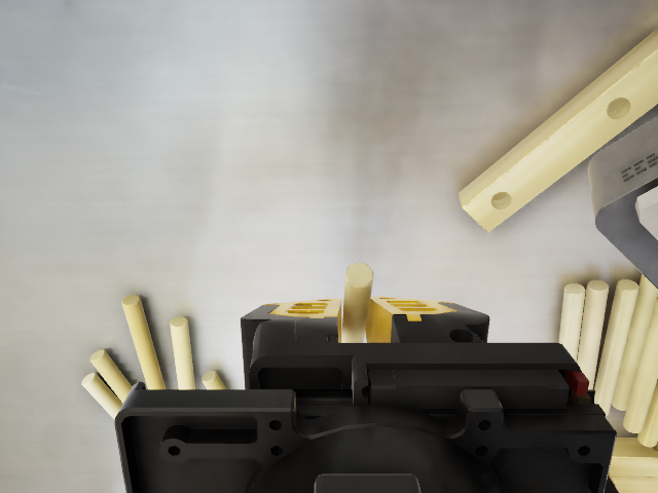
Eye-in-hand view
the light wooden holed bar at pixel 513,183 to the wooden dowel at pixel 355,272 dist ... 8.6 cm
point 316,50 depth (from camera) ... 21.1 cm
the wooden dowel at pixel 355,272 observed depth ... 17.5 cm
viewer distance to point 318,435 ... 10.6 cm
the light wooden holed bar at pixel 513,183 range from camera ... 21.9 cm
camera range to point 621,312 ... 25.6 cm
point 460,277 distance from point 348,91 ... 10.5 cm
